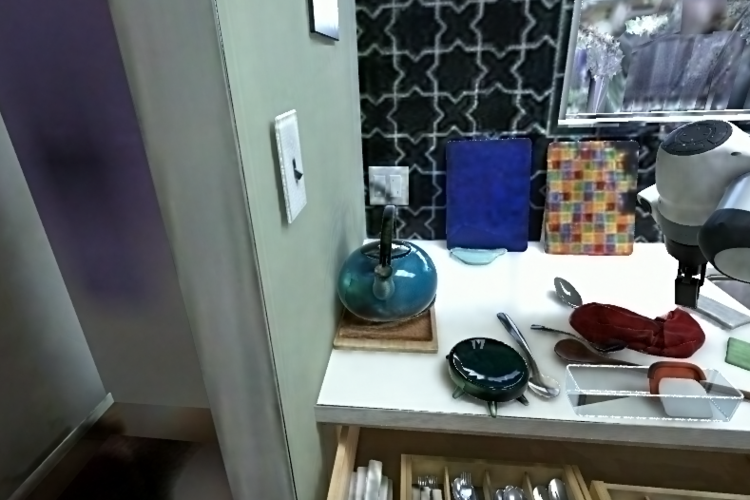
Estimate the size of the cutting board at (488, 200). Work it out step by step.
Physical size: about 31.0 cm
Edge pixels: (488, 139), (488, 250)
Size in pixels = 250 - 139 = 111 px
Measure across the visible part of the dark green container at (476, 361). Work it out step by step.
Physical size: about 12.3 cm
Edge pixels: (455, 382), (529, 369)
Size in pixels = sqrt((529 - 455)^2 + (382 - 369)^2) = 75 px
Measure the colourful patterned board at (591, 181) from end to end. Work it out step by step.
Physical size: about 30.8 cm
Edge pixels: (589, 255), (593, 141)
Size in pixels = sqrt((593 - 589)^2 + (255 - 141)^2) = 114 px
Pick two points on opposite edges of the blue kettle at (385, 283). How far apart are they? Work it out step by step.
Physical size: about 18.4 cm
Edge pixels: (360, 317), (415, 245)
Size in pixels = sqrt((415 - 360)^2 + (317 - 245)^2) = 91 px
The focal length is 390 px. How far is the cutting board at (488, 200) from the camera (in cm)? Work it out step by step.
Depth = focal length * physical size / size in pixels = 390 * 31.0 / 111 = 108.9 cm
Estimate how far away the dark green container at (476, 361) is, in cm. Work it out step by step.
Depth = focal length * physical size / size in pixels = 390 * 12.3 / 75 = 64.0 cm
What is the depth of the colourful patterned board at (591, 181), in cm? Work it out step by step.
Depth = focal length * physical size / size in pixels = 390 * 30.8 / 114 = 105.4 cm
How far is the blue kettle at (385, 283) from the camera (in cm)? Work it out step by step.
Depth = focal length * physical size / size in pixels = 390 * 18.4 / 91 = 78.9 cm
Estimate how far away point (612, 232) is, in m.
1.064
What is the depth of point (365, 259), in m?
0.773
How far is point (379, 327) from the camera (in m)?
0.784
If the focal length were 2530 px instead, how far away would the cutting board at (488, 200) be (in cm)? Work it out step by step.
Depth = focal length * physical size / size in pixels = 2530 * 31.0 / 111 = 706.6 cm
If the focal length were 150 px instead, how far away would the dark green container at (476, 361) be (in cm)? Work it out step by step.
Depth = focal length * physical size / size in pixels = 150 * 12.3 / 75 = 24.6 cm
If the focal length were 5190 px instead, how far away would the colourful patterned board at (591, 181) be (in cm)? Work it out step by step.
Depth = focal length * physical size / size in pixels = 5190 * 30.8 / 114 = 1402.2 cm
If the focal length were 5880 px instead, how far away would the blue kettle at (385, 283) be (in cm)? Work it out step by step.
Depth = focal length * physical size / size in pixels = 5880 * 18.4 / 91 = 1188.9 cm
